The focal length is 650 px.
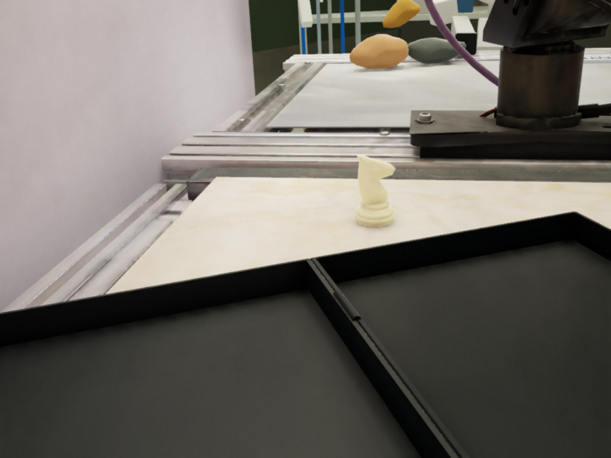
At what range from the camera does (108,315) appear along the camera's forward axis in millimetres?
297

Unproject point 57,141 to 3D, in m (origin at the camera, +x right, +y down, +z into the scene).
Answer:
(-0.155, -0.055, 0.407)

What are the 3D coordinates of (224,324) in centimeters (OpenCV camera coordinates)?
(-3.7, 4.3, 29.5)

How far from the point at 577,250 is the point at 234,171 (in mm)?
276

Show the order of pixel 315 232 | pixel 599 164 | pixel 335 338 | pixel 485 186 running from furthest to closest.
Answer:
pixel 599 164 > pixel 485 186 > pixel 315 232 > pixel 335 338

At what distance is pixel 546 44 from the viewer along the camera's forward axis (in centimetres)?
49.0

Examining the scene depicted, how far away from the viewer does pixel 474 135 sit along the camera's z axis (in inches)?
20.14

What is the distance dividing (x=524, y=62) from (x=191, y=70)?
0.307 meters

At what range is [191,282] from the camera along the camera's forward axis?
0.303 meters

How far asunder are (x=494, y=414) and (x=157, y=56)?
425 millimetres

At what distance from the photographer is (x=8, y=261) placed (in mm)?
364

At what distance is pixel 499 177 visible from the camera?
0.481 m

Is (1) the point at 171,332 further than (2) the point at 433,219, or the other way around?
(2) the point at 433,219

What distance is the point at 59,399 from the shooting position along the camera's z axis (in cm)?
25.0

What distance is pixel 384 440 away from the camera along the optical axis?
0.221m

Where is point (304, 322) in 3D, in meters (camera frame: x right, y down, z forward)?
(-0.001, 0.042, 0.294)

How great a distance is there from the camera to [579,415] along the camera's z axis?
0.228 meters

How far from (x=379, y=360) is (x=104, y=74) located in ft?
1.054

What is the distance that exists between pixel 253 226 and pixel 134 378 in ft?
0.554

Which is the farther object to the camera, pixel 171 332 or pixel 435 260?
pixel 435 260

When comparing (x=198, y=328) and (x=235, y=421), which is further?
(x=198, y=328)

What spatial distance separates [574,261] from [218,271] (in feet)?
0.617

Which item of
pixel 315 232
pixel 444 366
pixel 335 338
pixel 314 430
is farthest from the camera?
pixel 315 232
